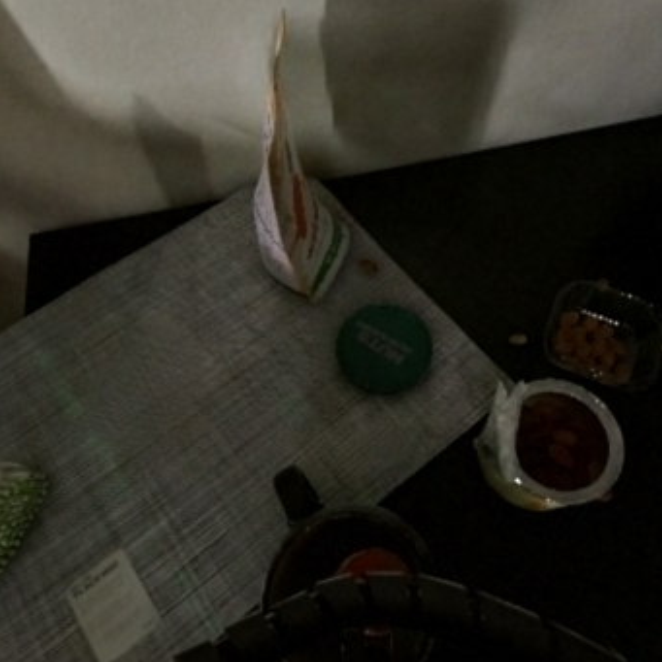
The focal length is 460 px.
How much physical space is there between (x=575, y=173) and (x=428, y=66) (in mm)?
199

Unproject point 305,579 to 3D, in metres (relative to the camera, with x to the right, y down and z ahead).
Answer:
(-0.013, 0.178, 0.318)

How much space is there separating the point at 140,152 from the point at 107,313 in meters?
0.151

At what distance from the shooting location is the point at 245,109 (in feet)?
1.404

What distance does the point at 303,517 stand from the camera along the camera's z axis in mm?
264

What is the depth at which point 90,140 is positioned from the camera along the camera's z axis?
433mm

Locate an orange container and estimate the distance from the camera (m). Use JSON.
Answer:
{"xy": [497, 437], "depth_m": 0.299}

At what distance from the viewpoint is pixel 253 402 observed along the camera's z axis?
39.4 cm

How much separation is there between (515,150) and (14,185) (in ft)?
1.643

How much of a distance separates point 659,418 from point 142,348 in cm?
45.0

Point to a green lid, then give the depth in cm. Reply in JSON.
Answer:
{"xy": [393, 354], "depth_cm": 39.4}

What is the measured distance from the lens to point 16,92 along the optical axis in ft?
1.273

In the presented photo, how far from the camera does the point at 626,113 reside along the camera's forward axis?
0.498m

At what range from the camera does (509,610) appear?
0.268ft

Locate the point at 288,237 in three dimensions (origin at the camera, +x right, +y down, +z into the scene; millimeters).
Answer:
(-24, -63, 331)

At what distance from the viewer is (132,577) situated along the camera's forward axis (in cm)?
34.1
